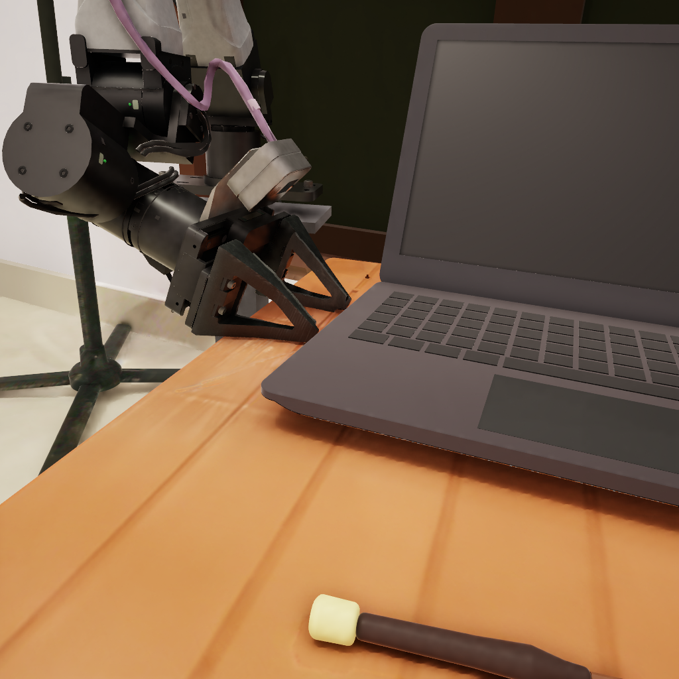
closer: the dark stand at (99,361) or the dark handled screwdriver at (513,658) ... the dark handled screwdriver
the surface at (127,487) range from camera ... 24.4 centimetres
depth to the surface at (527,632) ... 18.6 centimetres
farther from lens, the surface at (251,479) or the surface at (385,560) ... the surface at (251,479)
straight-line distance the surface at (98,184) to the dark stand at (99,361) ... 86.5 centimetres
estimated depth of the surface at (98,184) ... 34.9 centimetres
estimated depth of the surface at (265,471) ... 25.8 centimetres
